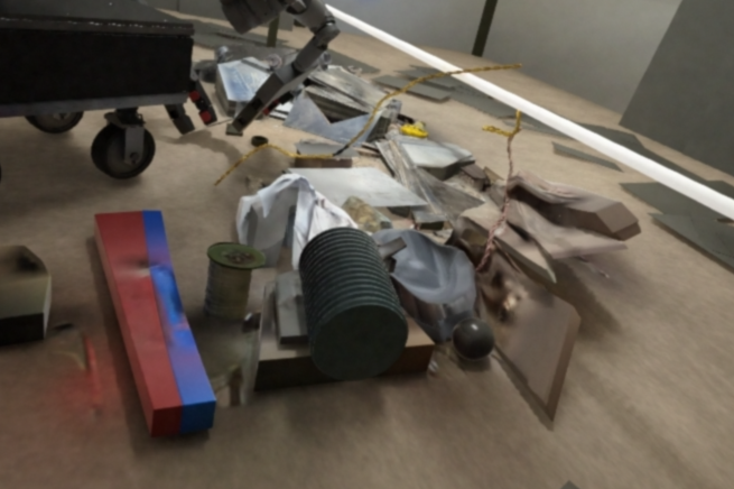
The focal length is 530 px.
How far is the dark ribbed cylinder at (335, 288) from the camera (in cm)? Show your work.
Actual size ≈ 24.9 cm
Edge pixels: (329, 228), (345, 381)
Size in the image = √((345 − 329)² + (381 − 228)²) = 154 px
Distance from the camera = focal length × actual size / size in the image = 530 × 24.9 / 154 = 85.7 cm
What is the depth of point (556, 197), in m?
1.22
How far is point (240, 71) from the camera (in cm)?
211.7
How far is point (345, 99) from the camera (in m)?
2.07
